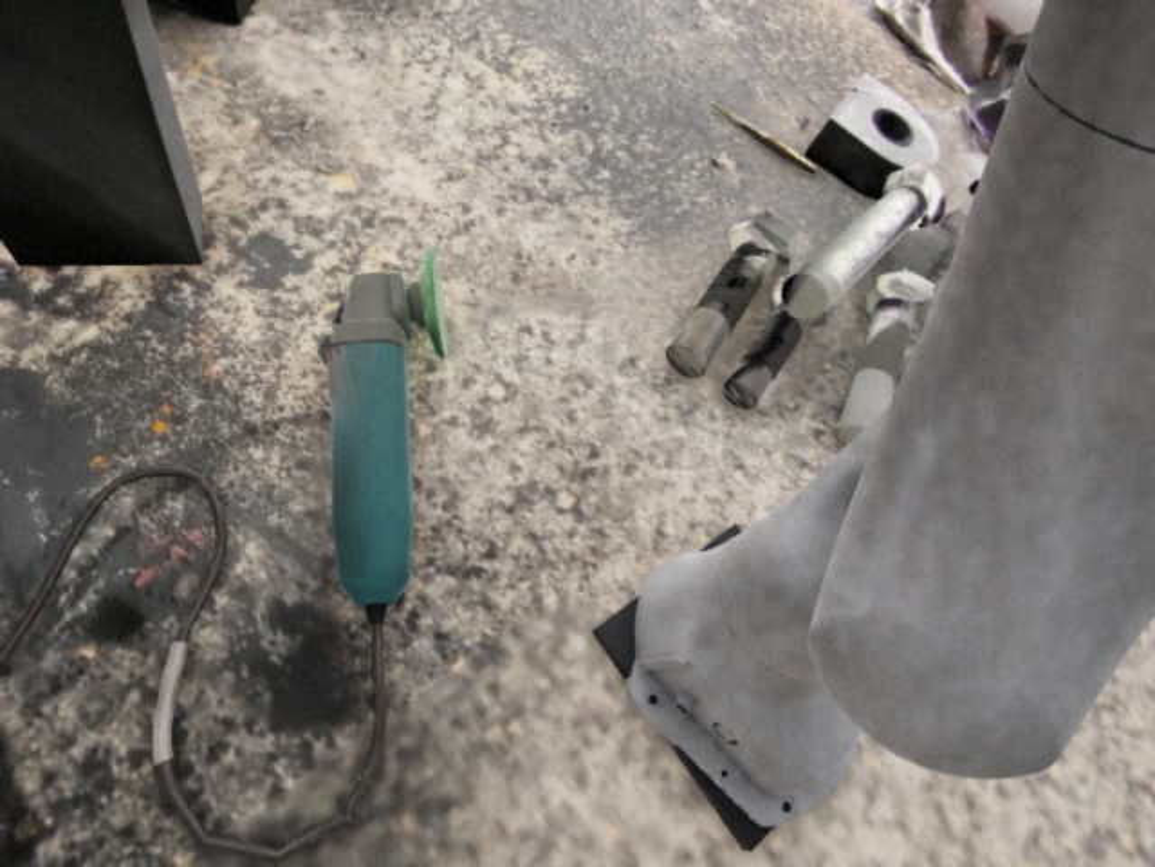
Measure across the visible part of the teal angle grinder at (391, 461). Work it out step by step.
Actual span ≈ 27.5 cm
Edge pixels: (377, 272), (402, 592)
Span in the image = √((402 − 377)² + (592 − 272)²) = 321 px
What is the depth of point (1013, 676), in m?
0.241
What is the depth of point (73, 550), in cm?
53.2
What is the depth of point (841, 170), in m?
0.933
